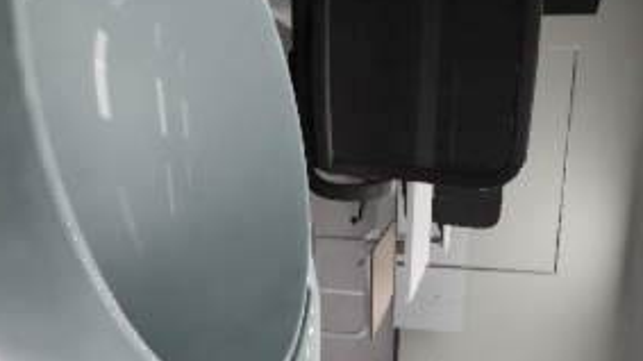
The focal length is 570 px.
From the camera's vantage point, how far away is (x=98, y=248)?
0.359 feet

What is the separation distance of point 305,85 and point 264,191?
137.0 cm

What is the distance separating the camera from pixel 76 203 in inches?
4.33

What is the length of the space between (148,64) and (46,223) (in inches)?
2.93

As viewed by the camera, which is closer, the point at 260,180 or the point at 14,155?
the point at 14,155

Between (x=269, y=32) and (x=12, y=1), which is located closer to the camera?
(x=12, y=1)

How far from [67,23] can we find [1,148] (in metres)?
0.066

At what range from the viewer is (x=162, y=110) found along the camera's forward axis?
0.122m

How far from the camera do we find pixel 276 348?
0.316 feet

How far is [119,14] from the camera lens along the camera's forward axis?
112mm

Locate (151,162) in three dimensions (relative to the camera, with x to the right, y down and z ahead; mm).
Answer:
(-35, -3, 122)

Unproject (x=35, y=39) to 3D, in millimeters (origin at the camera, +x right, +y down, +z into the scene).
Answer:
(-47, -22, 104)

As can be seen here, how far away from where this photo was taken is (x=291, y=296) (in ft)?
0.356

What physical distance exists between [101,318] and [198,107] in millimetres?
76

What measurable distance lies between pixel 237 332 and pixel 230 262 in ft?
0.060

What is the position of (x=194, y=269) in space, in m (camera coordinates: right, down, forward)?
(-0.025, 0.018, 0.116)

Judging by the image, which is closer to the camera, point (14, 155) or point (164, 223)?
point (14, 155)

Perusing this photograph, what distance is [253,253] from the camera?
118 millimetres

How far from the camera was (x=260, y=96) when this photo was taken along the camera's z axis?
12.3cm

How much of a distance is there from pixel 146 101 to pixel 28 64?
73mm

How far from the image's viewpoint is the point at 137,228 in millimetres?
117
